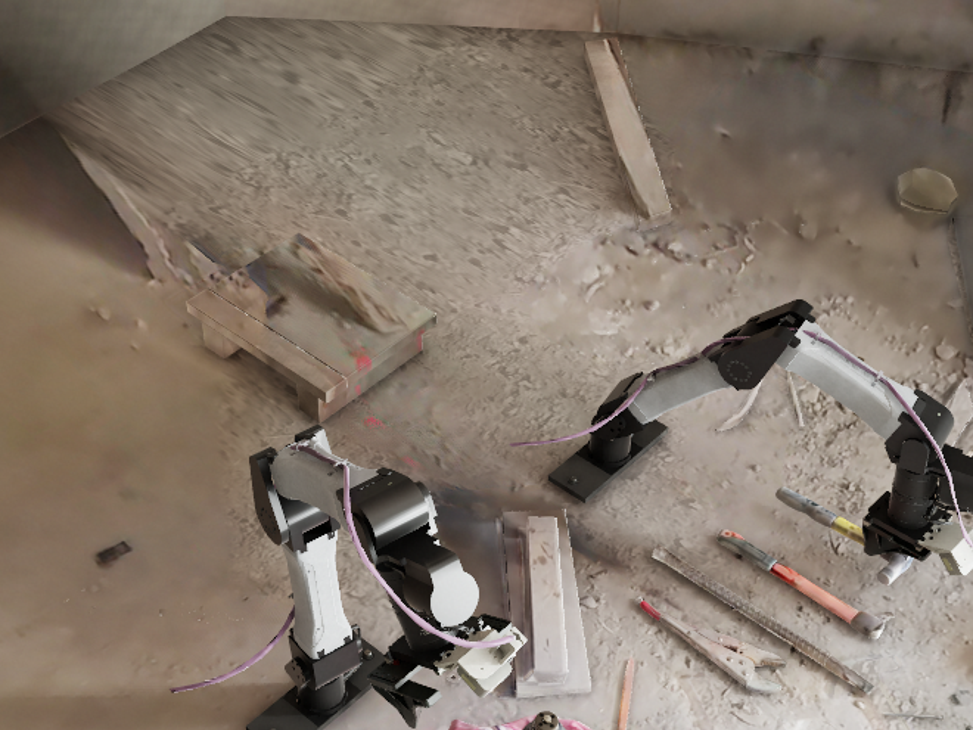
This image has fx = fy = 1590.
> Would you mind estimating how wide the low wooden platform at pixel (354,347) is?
About 0.32 m.
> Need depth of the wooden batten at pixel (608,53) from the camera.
About 3.30 m.
